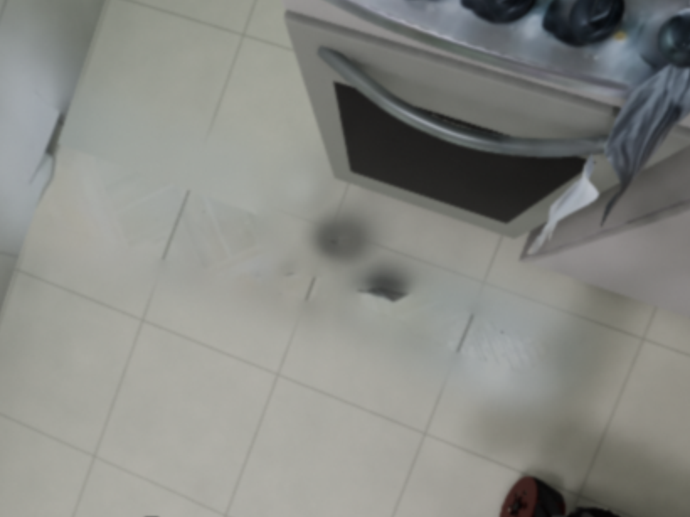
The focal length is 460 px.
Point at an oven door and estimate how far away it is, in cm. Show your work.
Location: (413, 135)
Edges: (308, 97), (614, 186)
Size in the image = √((614 - 308)² + (186 - 97)²) = 319 px
Actual size ≈ 49.6 cm
Distance = focal length × actual size / size in the image = 460 × 49.6 / 319 = 71.5 cm
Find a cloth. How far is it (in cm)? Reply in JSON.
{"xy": [655, 105], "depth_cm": 42.8}
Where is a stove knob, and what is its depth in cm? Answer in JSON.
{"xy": [674, 36], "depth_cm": 39.7}
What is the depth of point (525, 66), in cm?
43.9
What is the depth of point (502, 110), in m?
0.58
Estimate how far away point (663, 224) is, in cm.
63.2
